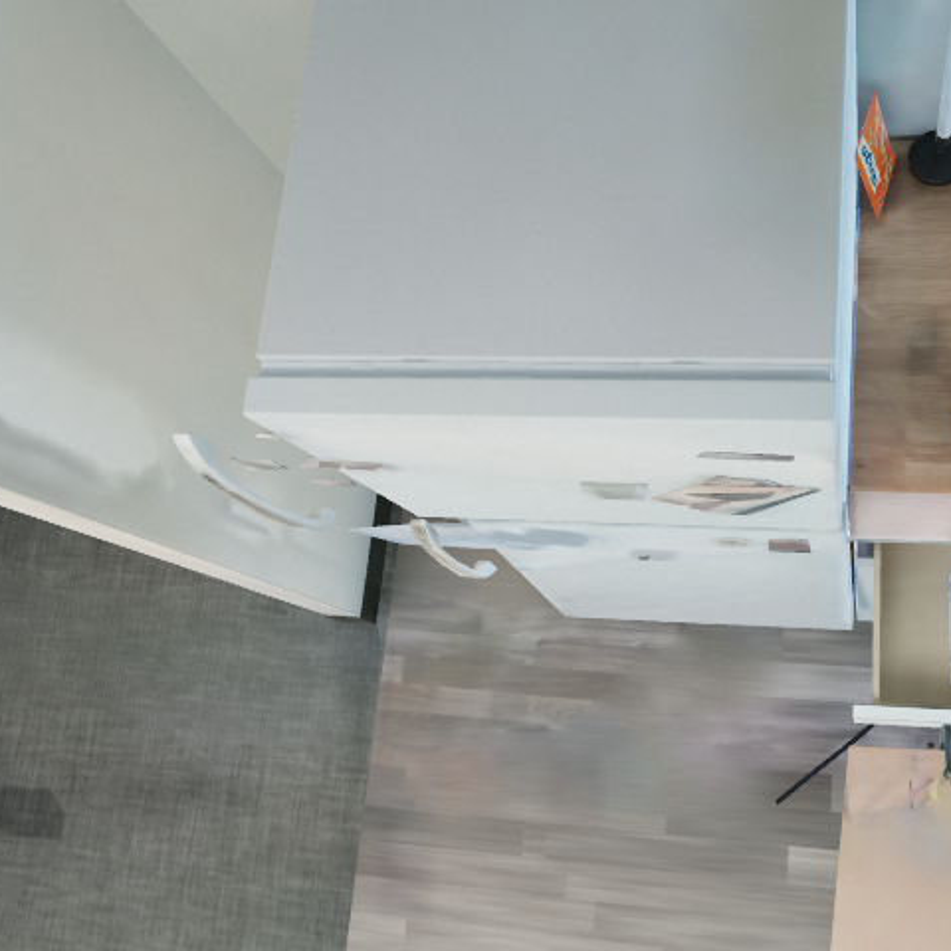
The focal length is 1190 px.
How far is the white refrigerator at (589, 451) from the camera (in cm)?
147.5
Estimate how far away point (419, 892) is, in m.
2.88
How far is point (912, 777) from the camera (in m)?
1.96
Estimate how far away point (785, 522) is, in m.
1.68
